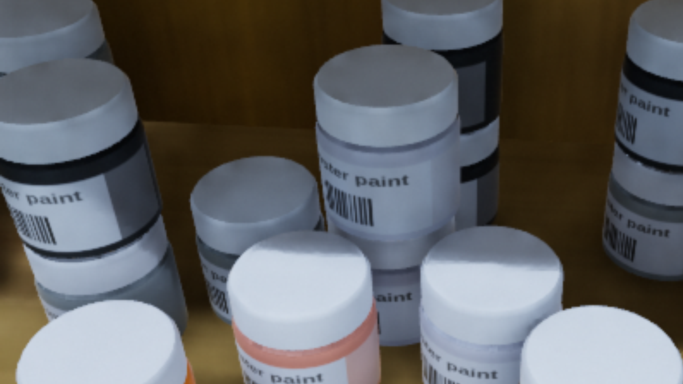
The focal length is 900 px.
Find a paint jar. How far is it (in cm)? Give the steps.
Position in the image: (54, 225)
Edges: (14, 218), (155, 174)
Span in the image = √((155 − 14)² + (218 − 174)²) = 148 px
Actual span ≈ 4.6 cm
Depth = focal length × actual span ÷ span in the image = 900 × 4.6 ÷ 148 = 28.0 cm
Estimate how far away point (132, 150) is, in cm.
28.9
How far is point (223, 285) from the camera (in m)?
0.331
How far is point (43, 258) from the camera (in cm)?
29.9
